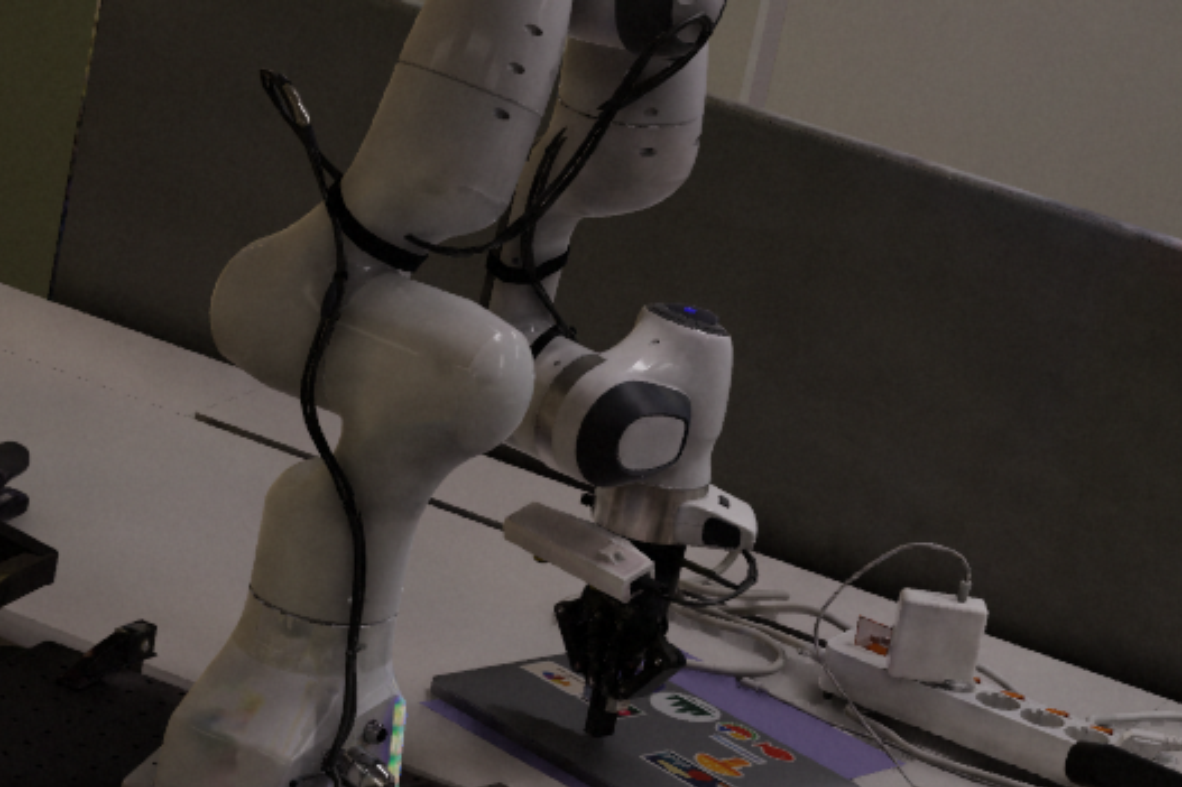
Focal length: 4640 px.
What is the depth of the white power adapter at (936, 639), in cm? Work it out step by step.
Actual size ≈ 7.6 cm
Opposite edges: (929, 681), (944, 594)
Apparent size = √((944 − 929)² + (681 − 594)²) = 88 px
Depth = focal length × actual size ÷ apparent size = 4640 × 7.6 ÷ 88 = 400.7 cm
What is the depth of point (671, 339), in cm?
357.5
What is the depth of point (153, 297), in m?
4.545
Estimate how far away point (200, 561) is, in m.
3.997
